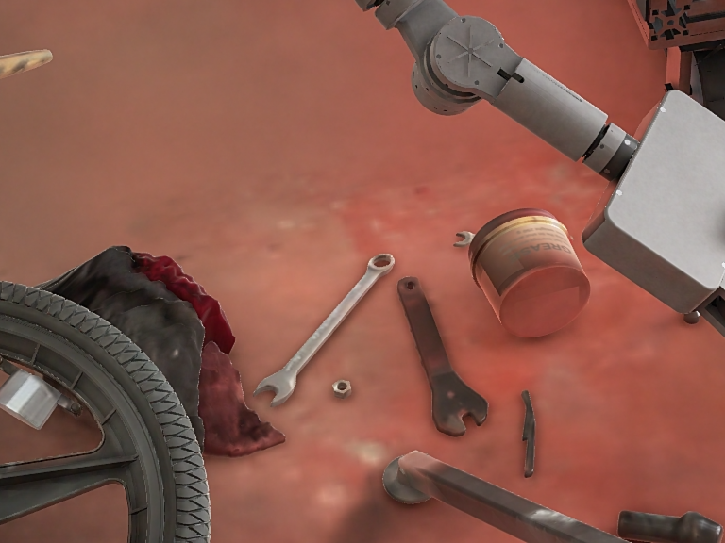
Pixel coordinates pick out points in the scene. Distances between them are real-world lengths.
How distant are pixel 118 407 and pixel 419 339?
1.075ft

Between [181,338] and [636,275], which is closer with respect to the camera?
[636,275]

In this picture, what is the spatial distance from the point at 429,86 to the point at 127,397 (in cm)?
37.8

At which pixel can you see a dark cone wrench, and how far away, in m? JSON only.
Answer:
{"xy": [444, 400], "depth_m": 1.712}

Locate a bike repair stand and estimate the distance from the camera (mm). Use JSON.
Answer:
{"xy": [486, 501], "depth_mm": 1473}

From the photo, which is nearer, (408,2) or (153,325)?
(408,2)

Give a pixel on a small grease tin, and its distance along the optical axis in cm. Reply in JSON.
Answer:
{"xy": [548, 271], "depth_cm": 169.4}

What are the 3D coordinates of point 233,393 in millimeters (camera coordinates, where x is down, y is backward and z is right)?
(116, -1722, -122)

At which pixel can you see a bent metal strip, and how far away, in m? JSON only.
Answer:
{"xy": [529, 472], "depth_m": 1.647}

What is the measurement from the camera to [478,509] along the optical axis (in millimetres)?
1497

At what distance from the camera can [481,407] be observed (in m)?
1.702

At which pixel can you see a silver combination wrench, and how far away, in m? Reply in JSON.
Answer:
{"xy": [287, 373], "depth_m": 1.749}

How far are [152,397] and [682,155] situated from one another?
1.646 ft

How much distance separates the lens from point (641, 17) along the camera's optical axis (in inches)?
67.81

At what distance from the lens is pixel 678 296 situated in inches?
58.72

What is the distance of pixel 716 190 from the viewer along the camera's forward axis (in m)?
1.529

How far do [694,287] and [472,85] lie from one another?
0.817 feet

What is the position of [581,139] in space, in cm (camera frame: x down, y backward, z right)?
(-11.0, -151.3, 18.2)

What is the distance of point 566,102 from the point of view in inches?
59.55

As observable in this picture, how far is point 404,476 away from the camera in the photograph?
1634mm

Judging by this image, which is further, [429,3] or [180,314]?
[180,314]

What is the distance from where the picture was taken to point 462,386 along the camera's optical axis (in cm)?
172.2
